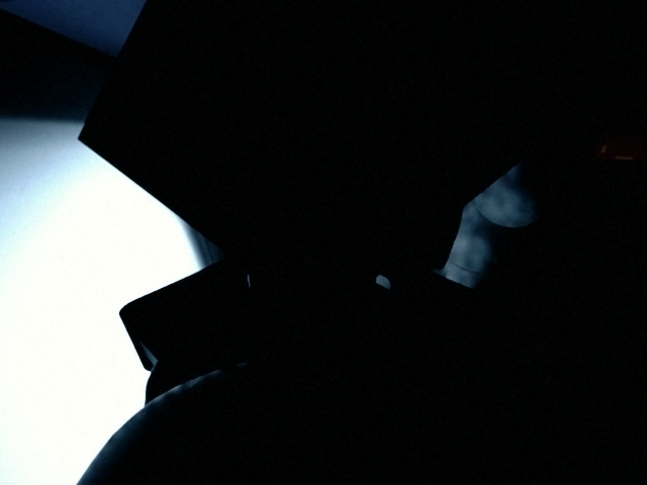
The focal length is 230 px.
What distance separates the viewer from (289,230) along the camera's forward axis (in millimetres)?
163

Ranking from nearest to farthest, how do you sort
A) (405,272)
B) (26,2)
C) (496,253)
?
(405,272)
(26,2)
(496,253)

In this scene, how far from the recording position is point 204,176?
149 millimetres

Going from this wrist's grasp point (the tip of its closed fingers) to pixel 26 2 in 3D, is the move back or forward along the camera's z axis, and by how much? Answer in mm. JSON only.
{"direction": "forward", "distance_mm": 116}

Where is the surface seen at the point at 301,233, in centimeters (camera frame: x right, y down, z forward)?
(-1.3, -0.5, 13.5)

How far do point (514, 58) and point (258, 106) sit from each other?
0.14 metres

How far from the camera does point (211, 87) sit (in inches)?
5.13

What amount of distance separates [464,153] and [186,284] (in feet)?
0.54

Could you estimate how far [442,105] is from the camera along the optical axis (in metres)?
0.13

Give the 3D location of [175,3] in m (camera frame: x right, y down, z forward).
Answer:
(-0.074, -0.120, 0.117)

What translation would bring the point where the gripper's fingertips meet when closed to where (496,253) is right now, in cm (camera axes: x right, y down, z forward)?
(44.2, 3.0, 42.8)

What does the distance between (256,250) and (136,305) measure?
0.05 metres

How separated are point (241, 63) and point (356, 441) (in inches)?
6.41

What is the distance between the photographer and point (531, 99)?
0.13 m

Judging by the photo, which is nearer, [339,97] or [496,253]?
[339,97]

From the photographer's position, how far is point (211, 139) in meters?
0.14

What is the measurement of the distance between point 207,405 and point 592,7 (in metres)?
0.22

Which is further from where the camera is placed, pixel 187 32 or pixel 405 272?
pixel 187 32

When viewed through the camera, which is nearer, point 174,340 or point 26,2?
point 174,340

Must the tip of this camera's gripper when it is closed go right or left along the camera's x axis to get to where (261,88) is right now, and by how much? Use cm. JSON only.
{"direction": "left", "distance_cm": 2.8}

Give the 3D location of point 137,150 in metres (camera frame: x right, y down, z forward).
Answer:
(-0.114, -0.057, 0.143)

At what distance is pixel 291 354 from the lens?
0.06 metres

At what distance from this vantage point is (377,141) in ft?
0.46

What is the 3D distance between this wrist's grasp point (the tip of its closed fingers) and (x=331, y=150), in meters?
0.06

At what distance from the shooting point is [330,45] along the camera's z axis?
0.403 feet

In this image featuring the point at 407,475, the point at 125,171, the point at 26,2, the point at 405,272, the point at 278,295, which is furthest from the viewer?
the point at 26,2

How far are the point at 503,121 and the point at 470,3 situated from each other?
0.06 m
